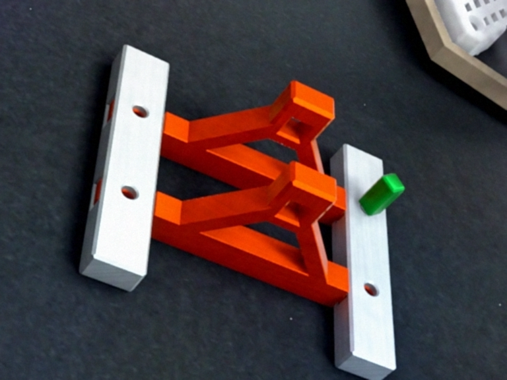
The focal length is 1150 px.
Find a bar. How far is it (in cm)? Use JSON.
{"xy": [135, 72], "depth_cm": 39.5}
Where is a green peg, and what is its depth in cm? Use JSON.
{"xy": [383, 200], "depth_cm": 40.8}
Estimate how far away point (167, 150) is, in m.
0.391
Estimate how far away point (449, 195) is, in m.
0.471
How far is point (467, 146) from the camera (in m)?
0.499
